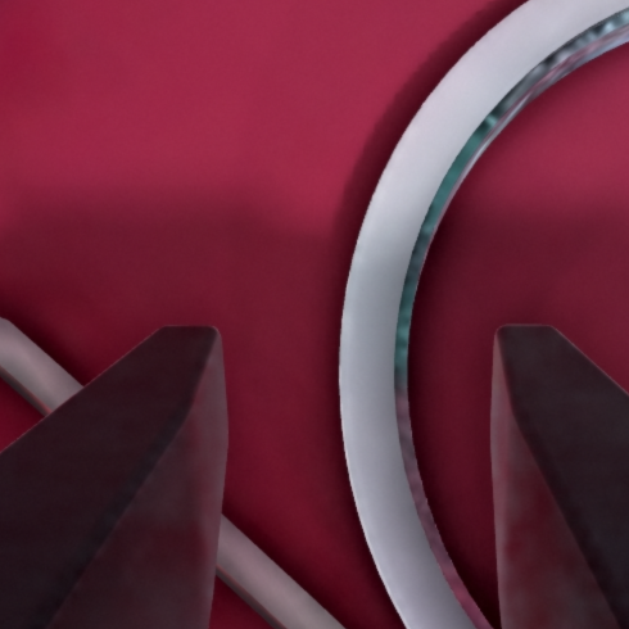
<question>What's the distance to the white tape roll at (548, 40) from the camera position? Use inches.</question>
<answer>5.0 inches</answer>
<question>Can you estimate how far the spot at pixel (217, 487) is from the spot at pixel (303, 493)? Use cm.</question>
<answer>3.6 centimeters</answer>
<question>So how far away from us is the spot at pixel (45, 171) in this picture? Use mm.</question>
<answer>135 millimeters</answer>
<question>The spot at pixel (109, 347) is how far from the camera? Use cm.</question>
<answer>13.2 centimeters</answer>
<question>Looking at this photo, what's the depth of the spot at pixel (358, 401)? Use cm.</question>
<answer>12.3 centimeters</answer>
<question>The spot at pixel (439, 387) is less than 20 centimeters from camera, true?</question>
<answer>yes</answer>
